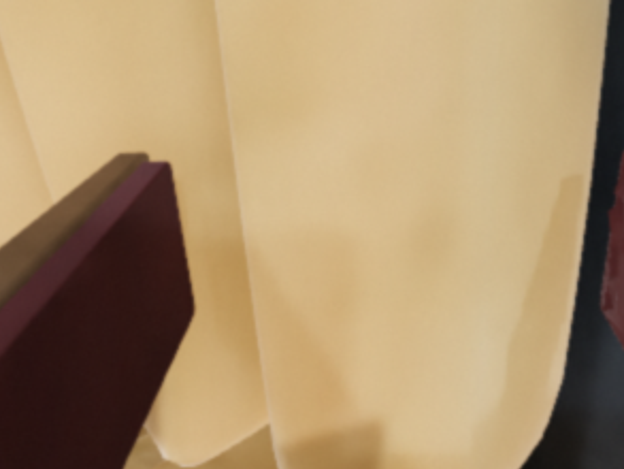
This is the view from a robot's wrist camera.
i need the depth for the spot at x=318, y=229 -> Approx. 77 mm.
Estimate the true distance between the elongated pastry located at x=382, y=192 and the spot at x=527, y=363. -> Approx. 40 mm.
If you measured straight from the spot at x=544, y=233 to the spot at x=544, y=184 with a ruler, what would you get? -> Approx. 8 mm.
